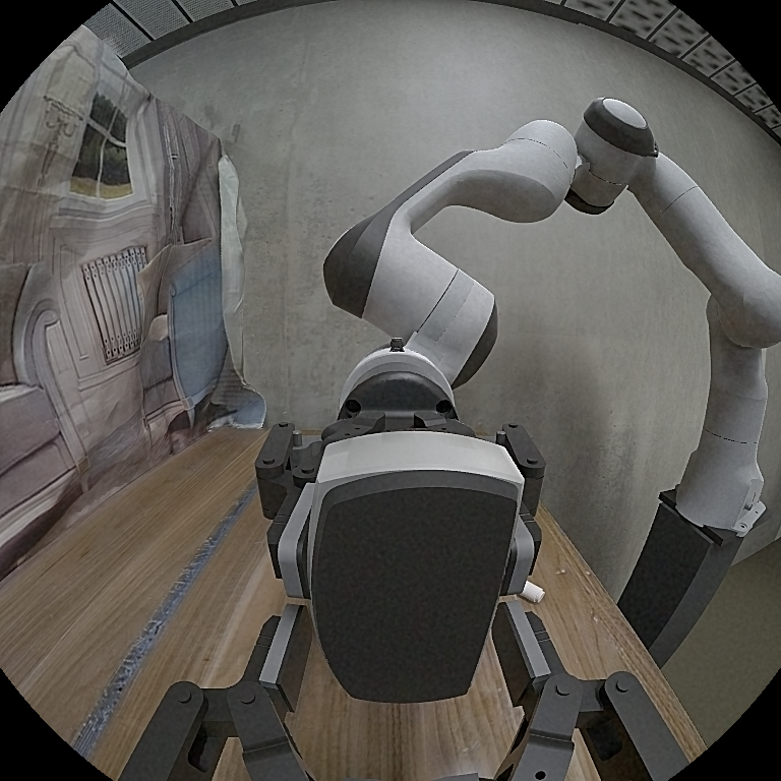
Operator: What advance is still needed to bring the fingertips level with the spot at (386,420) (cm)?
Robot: 9.5 centimetres
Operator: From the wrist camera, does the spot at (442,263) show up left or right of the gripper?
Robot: right
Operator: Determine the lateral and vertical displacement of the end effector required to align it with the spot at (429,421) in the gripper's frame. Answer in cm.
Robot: right by 1.4 centimetres, up by 6.0 centimetres
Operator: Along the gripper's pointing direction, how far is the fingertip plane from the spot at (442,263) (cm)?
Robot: 21.8 centimetres
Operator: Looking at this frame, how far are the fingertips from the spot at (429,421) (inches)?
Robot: 3.6 inches
